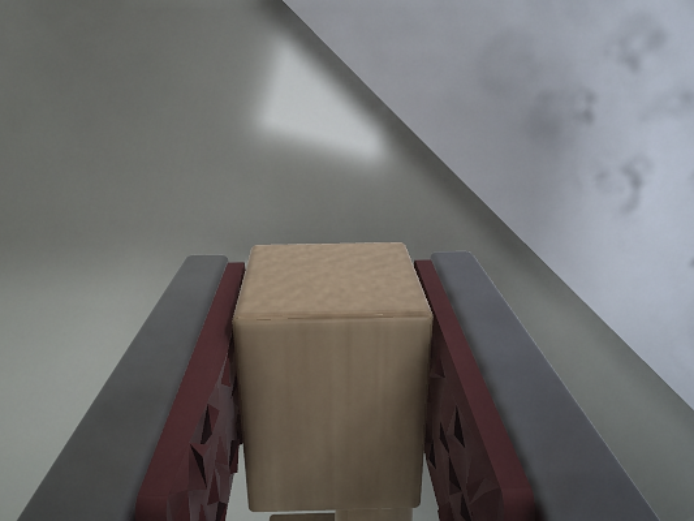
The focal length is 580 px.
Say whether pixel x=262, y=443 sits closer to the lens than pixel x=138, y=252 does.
Yes
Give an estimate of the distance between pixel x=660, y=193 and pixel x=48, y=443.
14.9 cm
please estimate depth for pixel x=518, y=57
11.3 cm
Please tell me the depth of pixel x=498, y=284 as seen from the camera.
13.3 cm
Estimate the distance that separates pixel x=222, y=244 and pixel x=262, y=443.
6.8 cm
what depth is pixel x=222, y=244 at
12.2 cm
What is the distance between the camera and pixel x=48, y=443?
13.5 cm
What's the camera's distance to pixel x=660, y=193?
12.7 cm
